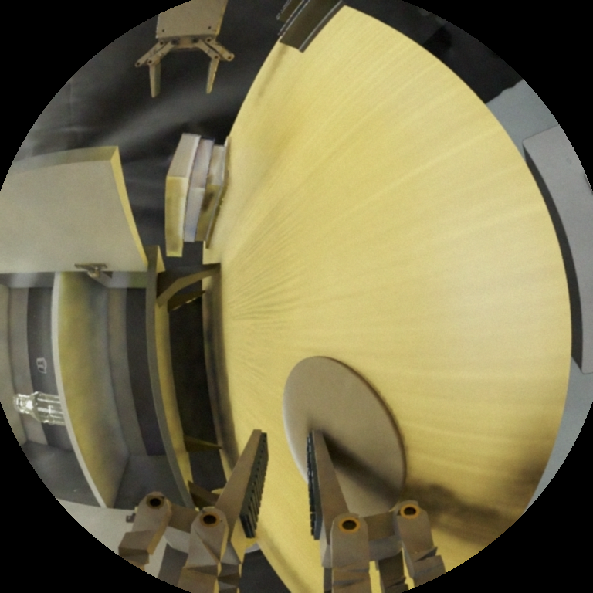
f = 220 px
1. So how far away from us is the point at (194, 465) in this picture? Roughly is fine.
roughly 58 cm
2. Estimate the real-world distance between the point at (184, 101) and the book at (180, 178). Roughly is fine.
roughly 58 cm
3. distance from camera to the book at (180, 178)? Roughly is fine.
roughly 29 cm
4. Of the two, the point at (76, 249) and the point at (469, 285), which is closest to the camera?
the point at (469, 285)
5. does the point at (307, 189) exceed 6 cm in distance from the camera
True or false?
true
